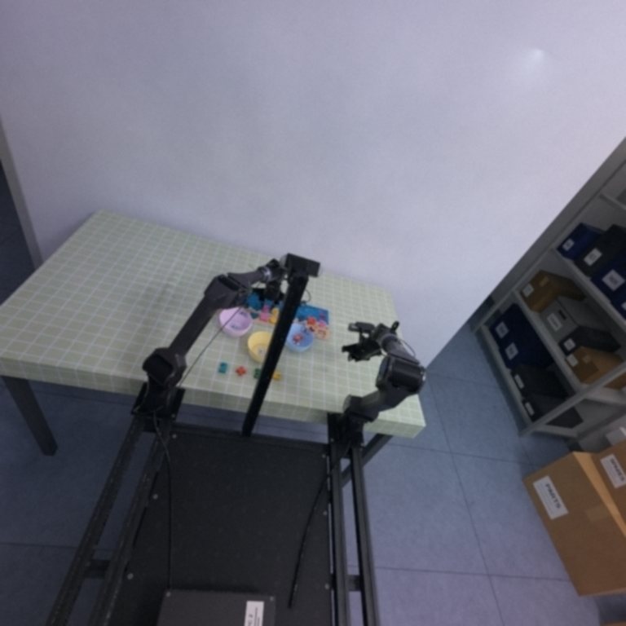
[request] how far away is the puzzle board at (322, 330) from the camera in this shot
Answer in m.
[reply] Its depth is about 1.39 m.
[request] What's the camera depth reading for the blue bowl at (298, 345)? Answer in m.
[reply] Its depth is about 1.30 m.
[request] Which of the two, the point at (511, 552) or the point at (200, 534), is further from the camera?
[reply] the point at (511, 552)
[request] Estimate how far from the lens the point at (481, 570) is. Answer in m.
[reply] The point at (481, 570) sits about 1.63 m away.
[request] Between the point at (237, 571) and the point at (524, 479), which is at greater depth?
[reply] The point at (524, 479) is further away.
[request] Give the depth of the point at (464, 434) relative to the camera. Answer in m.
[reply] About 2.20 m from the camera.
